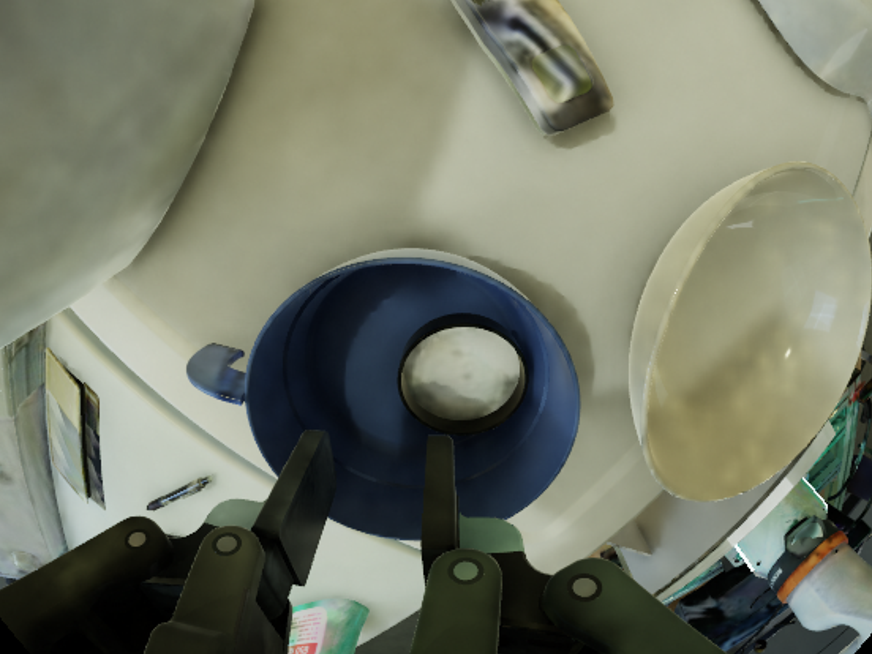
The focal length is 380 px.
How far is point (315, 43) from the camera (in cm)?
13.0
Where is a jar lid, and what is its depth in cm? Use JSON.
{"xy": [441, 387], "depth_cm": 15.5}
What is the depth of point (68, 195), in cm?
6.9
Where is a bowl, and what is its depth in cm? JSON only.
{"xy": [711, 379], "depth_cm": 15.7}
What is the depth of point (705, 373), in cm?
15.8
